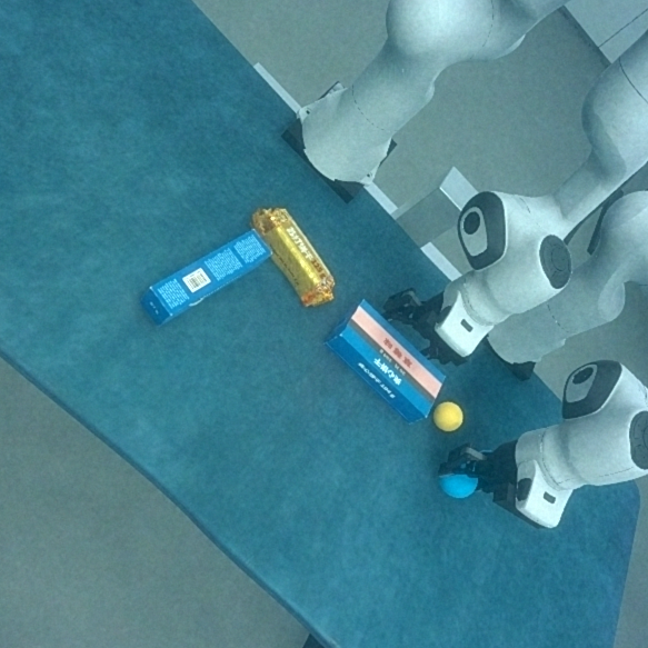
the spot at pixel x=440, y=35 vs the yellow ball at pixel x=449, y=412 closest: The spot at pixel x=440, y=35.
more distant of the spot at pixel x=502, y=339 / the yellow cookie pack at pixel x=295, y=252: The spot at pixel x=502, y=339.
farther from camera (the spot at pixel x=0, y=629 vs the large blue ball at pixel x=456, y=481): The spot at pixel x=0, y=629.
the blue oreo box at pixel x=190, y=288 camera depth: 85 cm.
camera distance difference the spot at pixel x=552, y=365 vs the spot at pixel x=487, y=466: 161 cm.
distance from camera to the spot at pixel x=490, y=213: 84 cm.
the spot at pixel x=159, y=532 z-depth: 147 cm.
